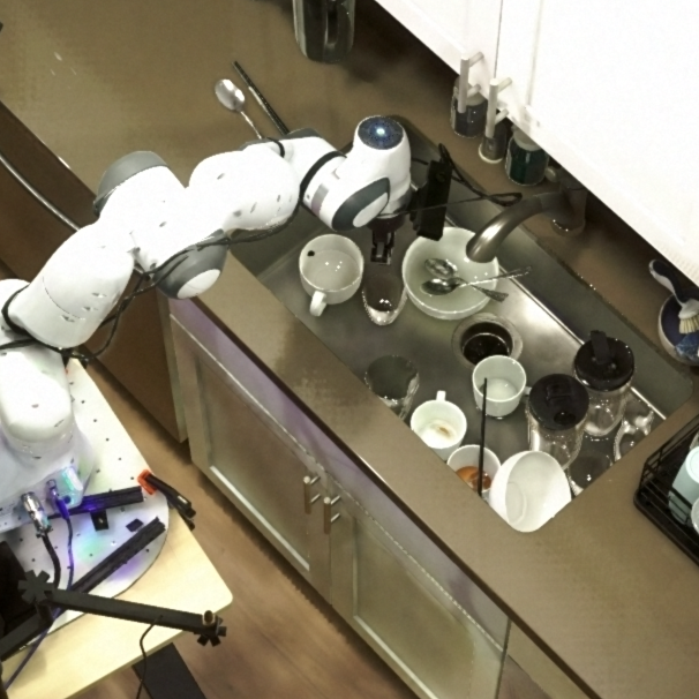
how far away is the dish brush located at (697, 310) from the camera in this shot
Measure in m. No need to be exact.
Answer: 3.6
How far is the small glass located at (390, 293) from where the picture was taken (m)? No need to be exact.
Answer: 3.9
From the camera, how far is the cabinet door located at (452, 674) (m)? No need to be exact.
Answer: 3.9
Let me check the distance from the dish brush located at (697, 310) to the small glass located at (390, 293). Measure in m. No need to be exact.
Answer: 0.6
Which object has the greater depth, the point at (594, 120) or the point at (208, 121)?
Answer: point at (208, 121)
